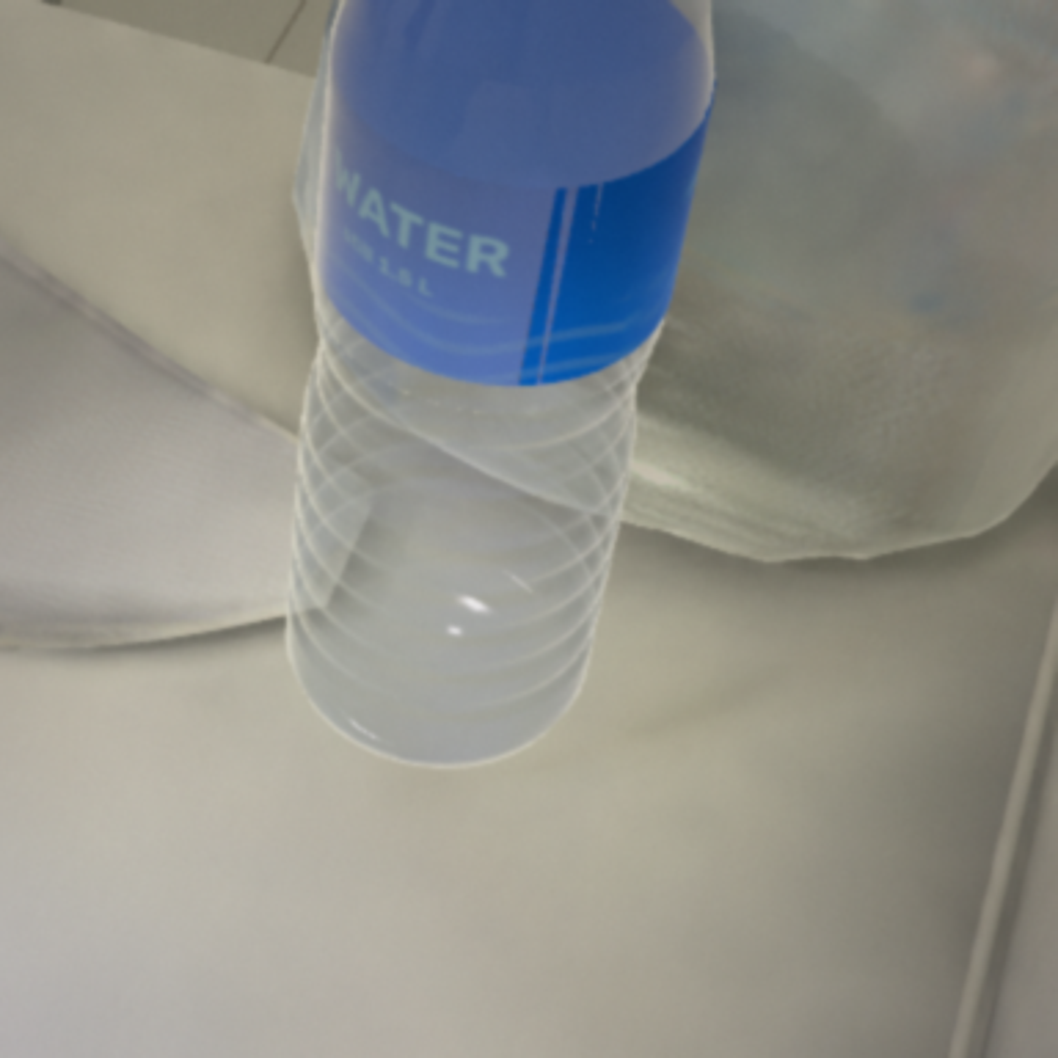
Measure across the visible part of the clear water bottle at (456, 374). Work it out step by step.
Real span ≈ 8.3 cm
Edges: (311, 363), (635, 389)
Span in the image = sqrt((635 - 311)^2 + (389 - 363)^2) = 325 px
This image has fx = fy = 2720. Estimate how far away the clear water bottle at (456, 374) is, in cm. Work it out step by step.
Distance from the camera = focal length * real span / span in the image = 2720 * 8.3 / 325 = 69.5 cm
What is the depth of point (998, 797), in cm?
76.8
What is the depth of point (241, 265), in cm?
89.2
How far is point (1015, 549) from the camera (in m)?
0.832
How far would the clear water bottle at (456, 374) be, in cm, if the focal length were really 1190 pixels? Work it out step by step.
Distance from the camera = focal length * real span / span in the image = 1190 * 8.3 / 325 = 30.4 cm
